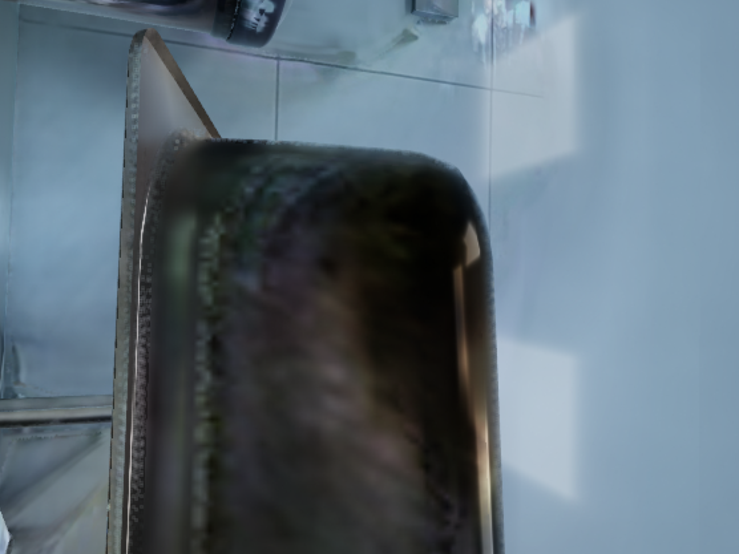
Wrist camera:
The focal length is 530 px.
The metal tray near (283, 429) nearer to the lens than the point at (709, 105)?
yes
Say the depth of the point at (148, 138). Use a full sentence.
Relative to the camera, the point at (148, 138) sits at a depth of 133 mm.
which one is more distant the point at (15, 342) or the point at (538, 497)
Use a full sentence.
Seen from the camera, of the point at (15, 342) and the point at (538, 497) the further one is the point at (538, 497).
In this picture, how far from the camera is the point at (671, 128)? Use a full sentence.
Measured from the camera, the point at (671, 128) is 1148 mm away.
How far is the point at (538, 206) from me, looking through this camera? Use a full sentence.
The estimated depth of the point at (538, 206) from the camera is 1027 mm.
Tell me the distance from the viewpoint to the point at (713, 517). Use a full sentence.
The point at (713, 517) has a depth from the camera of 1198 mm.
